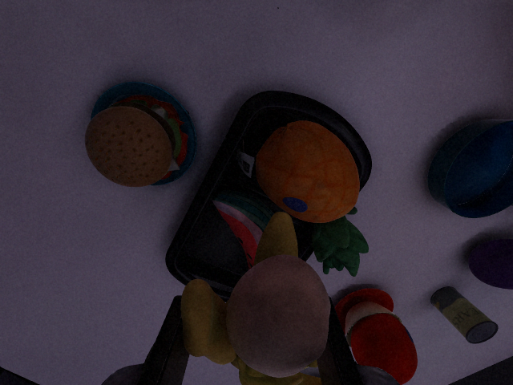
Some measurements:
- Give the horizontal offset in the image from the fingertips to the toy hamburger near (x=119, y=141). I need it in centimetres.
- 10.1 centimetres left
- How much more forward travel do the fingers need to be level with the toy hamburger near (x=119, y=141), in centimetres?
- 9.4 centimetres
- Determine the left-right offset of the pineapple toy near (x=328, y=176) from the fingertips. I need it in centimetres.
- 5.6 centimetres right
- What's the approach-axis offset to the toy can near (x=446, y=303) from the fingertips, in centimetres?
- 17.1 centimetres
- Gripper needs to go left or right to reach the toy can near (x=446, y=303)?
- right
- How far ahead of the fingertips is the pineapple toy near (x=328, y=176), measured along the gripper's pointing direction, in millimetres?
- 87 millimetres
